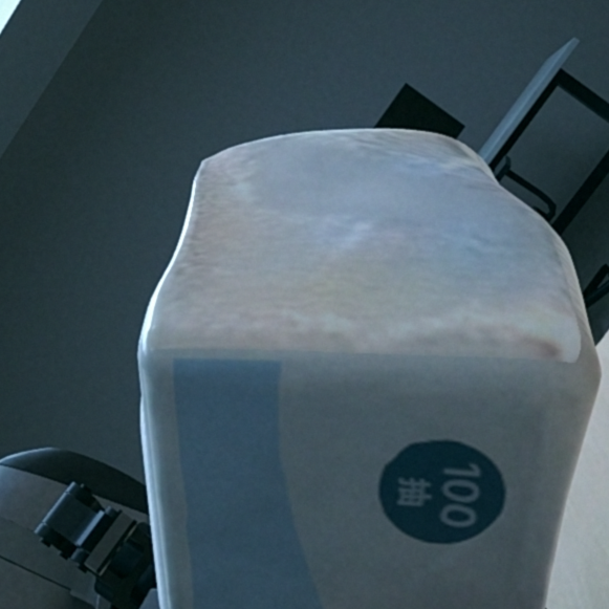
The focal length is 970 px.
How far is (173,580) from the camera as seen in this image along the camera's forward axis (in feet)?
0.523

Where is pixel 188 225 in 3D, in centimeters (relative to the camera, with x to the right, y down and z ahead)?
(-2.2, -1.5, 18.1)

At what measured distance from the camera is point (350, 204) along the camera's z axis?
18.0 cm

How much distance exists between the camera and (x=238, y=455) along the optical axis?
0.148m

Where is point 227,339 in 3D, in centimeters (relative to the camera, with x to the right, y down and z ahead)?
(-1.1, 0.5, 14.3)

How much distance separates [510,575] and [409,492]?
2.4cm

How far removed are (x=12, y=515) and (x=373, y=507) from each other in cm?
43.6

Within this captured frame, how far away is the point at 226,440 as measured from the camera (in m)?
0.147

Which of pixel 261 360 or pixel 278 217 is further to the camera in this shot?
pixel 278 217

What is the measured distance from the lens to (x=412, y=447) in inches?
5.67

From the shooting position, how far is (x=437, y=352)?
13.9 centimetres

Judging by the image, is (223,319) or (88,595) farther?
(88,595)

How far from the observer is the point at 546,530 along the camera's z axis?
15.1cm

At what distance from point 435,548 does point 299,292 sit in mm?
46

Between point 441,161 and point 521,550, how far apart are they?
7.6 cm

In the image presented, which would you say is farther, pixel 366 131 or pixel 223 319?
pixel 366 131

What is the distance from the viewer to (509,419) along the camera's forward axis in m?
0.139
